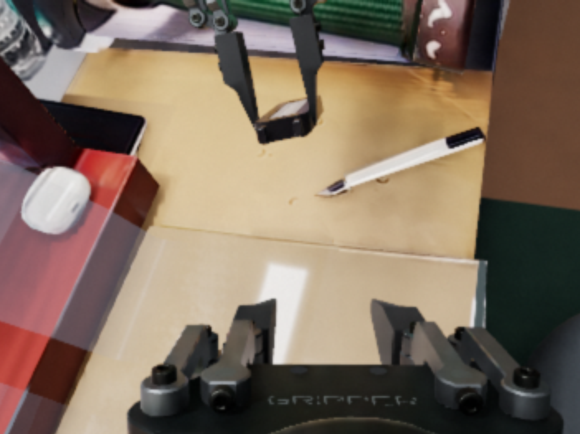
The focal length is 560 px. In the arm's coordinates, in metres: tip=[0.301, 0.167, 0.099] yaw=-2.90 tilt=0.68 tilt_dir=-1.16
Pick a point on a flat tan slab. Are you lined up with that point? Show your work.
Flat tan slab: pixel (199, 174)
Spot straight below the gripper: (350, 397)
Gap right in the image ≈ -0.135 m
Gap up in the image ≈ 0.210 m
Image right, in the arm's axes = (cos(yaw), sin(yaw)) = (cos(-2.90), sin(-2.90)) = (-0.971, -0.239)
Image up, in the arm's axes = (-sin(yaw), cos(yaw)) = (0.239, -0.971)
Move = gap right × image right + gap up × image up = -0.135 × (-0.971, -0.239) + 0.210 × (0.239, -0.971) = (0.181, -0.172) m
Goal = tip + move = (0.301, 0.167) + (0.181, -0.172) = (0.482, -0.005) m
Length of the move = √(0.181² + (-0.172)²) = 0.250 m
Lined up (within 0.02 m)? 0.250 ≥ 0.02, so no
